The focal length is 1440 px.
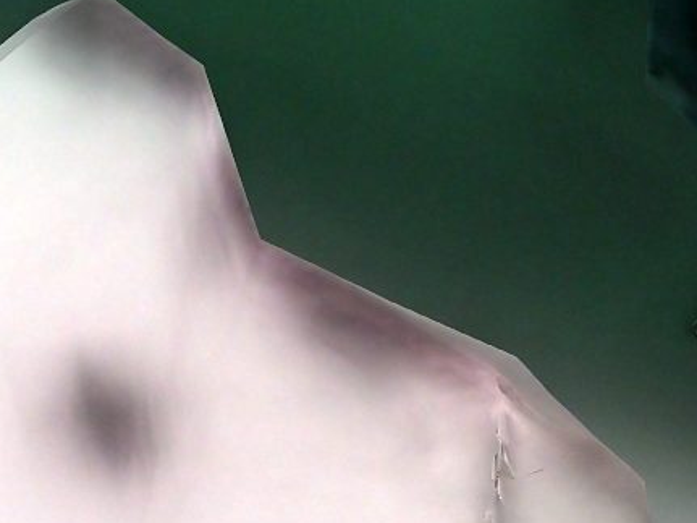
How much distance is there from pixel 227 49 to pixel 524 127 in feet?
0.140

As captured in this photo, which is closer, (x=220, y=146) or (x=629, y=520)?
(x=629, y=520)

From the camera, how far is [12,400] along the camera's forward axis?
0.103 meters

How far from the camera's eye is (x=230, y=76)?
0.199 metres

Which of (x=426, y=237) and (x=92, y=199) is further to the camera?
(x=426, y=237)

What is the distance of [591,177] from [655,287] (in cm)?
1.8

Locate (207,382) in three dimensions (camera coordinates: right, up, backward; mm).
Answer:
(-10, -9, -104)

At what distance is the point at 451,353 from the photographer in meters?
0.102

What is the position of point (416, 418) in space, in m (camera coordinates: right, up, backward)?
(0.005, -0.011, -0.102)

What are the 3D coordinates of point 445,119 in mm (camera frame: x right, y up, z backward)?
(13, 20, -202)

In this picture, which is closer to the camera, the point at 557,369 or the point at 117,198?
the point at 117,198

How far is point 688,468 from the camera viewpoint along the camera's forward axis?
0.208 m

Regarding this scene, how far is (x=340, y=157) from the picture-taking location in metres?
0.201

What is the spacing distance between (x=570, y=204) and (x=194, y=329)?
0.108m

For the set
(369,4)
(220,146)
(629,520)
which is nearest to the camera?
(629,520)

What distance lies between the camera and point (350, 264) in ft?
0.664

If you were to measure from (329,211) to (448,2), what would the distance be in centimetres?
3.3

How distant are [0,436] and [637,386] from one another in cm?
12.3

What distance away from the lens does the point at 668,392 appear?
0.207 metres

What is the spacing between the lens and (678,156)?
0.670ft

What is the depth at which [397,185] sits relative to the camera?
20.2 centimetres

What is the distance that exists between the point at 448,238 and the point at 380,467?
104 millimetres

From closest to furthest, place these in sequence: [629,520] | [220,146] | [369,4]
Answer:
[629,520] < [220,146] < [369,4]
